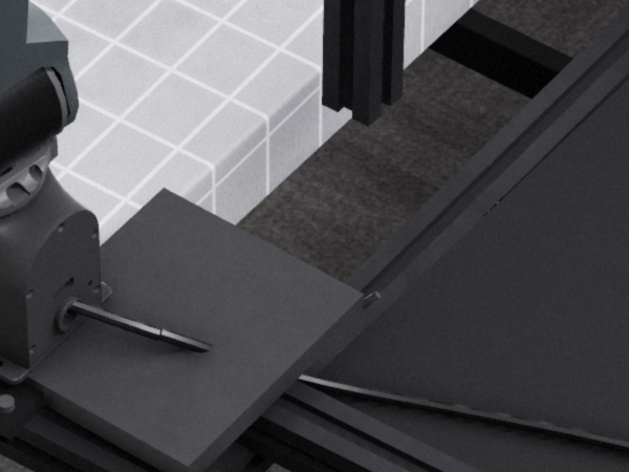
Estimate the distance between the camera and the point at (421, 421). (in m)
2.41 meters
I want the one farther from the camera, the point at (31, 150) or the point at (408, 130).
the point at (408, 130)
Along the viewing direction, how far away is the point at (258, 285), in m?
2.42 meters
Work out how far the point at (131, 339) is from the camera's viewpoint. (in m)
2.39 meters
